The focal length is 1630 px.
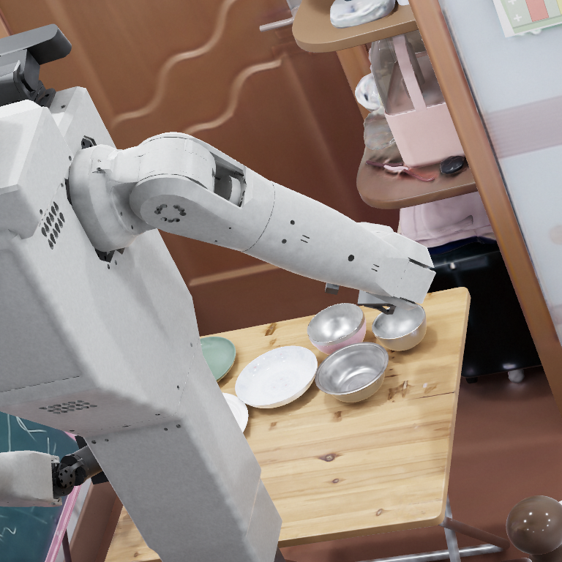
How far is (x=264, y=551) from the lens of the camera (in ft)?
9.021

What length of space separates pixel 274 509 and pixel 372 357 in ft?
1.800

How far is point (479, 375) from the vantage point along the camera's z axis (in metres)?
4.181

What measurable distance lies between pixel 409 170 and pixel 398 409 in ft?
2.573

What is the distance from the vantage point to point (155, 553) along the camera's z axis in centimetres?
309.1

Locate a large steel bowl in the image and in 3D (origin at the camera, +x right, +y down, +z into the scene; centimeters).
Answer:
(353, 372), at (14.6, 18.7, 330.3)

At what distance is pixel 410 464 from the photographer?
119.07 inches

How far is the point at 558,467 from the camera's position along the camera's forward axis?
3.876 metres

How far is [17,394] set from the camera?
231.6cm

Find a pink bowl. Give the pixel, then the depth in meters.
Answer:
(345, 327), 3.403 meters

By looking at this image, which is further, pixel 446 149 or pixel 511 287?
pixel 511 287

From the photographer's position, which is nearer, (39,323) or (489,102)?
(39,323)

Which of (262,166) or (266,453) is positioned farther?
(262,166)

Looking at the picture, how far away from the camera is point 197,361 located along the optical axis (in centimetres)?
262.1

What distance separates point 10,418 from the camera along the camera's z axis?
3.513m

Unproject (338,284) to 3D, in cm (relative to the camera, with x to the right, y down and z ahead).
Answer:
(8.7, 0.5, 246.9)

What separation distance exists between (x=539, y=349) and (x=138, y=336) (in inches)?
63.05

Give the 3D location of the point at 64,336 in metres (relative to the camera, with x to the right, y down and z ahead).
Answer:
(-0.298, 0.076, 2.234)

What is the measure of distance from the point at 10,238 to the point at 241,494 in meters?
0.732
